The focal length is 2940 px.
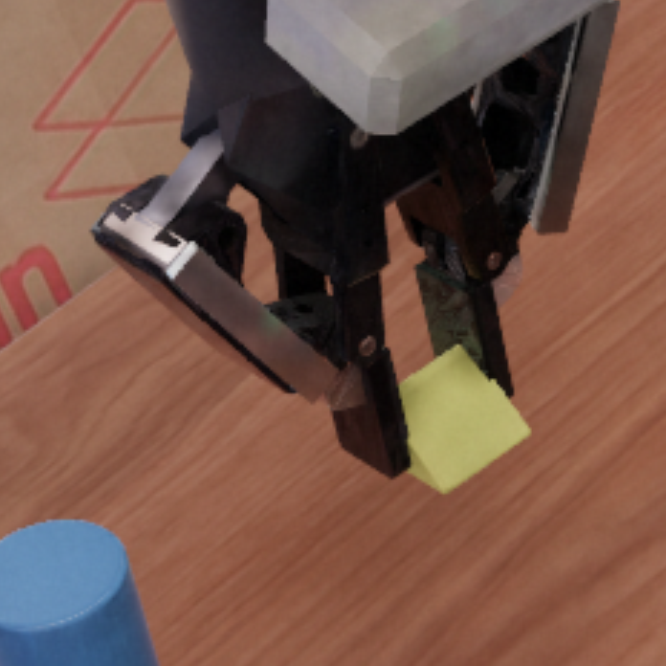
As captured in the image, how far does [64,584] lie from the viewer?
0.533m

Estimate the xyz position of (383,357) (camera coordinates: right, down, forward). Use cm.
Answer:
(1.2, 0.6, 69.2)

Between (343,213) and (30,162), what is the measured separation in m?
0.293

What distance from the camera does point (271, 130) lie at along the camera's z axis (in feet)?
2.106

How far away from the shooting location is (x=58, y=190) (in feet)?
3.084

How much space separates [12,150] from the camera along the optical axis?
3.043 feet

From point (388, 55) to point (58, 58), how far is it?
1.372 feet

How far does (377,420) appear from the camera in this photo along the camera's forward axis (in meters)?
0.700

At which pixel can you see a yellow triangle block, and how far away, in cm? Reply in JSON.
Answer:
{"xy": [455, 414], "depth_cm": 71.4}

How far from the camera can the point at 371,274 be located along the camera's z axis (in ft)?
2.203

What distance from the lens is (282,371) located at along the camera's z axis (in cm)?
66.3

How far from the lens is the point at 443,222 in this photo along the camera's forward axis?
0.694 m

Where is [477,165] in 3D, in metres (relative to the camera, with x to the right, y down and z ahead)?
(0.033, -0.039, 0.678)

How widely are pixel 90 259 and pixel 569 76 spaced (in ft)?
0.971
